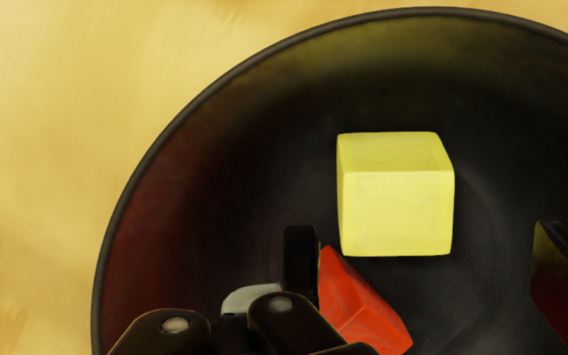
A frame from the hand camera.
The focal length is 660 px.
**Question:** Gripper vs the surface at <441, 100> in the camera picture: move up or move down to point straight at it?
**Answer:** up

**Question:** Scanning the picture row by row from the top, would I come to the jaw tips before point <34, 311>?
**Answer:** yes

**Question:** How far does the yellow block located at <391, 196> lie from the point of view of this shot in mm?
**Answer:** 198

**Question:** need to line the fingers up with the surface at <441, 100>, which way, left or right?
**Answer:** right

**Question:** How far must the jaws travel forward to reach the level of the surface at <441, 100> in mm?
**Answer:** 59

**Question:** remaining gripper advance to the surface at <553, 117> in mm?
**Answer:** 43

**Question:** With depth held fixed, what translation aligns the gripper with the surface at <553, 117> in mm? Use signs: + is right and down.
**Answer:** (+47, -24)

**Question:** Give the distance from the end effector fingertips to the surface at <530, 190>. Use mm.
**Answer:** 76

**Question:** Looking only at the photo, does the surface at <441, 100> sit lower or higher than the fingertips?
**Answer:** higher

